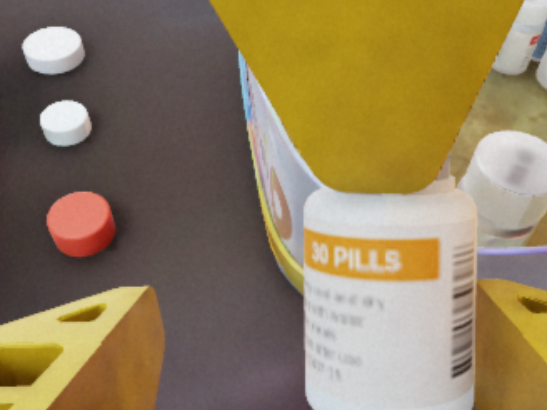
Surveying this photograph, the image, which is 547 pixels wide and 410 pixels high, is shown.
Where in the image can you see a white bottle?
(407, 269)

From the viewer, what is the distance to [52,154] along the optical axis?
31.1cm

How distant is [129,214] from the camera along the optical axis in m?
0.287

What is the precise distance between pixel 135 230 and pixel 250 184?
61 millimetres

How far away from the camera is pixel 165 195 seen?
0.967 feet

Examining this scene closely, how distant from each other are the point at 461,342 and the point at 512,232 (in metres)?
0.166

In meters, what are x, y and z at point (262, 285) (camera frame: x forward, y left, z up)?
(0.263, 0.005, -0.036)

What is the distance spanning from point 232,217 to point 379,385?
212mm

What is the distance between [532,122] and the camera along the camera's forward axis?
12.88 inches

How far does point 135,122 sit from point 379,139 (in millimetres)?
275

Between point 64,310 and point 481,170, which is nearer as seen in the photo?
point 64,310

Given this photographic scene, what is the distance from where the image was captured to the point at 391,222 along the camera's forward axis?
76 millimetres

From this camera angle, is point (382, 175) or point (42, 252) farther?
point (42, 252)

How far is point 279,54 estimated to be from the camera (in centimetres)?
6.2

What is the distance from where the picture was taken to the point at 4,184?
298mm

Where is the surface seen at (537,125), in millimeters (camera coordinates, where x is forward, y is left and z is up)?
(325, -150, 45)

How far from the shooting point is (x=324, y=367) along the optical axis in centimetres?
8.3

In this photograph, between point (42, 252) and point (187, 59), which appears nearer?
point (42, 252)
